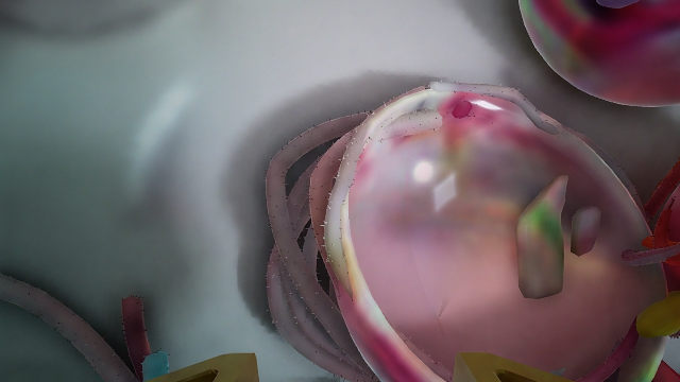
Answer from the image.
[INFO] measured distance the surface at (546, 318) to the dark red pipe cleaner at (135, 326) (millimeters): 131
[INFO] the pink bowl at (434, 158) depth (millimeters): 178
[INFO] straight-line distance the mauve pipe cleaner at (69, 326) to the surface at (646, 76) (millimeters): 194
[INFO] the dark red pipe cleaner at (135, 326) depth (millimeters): 155
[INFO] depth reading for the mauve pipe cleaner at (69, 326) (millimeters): 152
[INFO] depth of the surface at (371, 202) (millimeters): 169
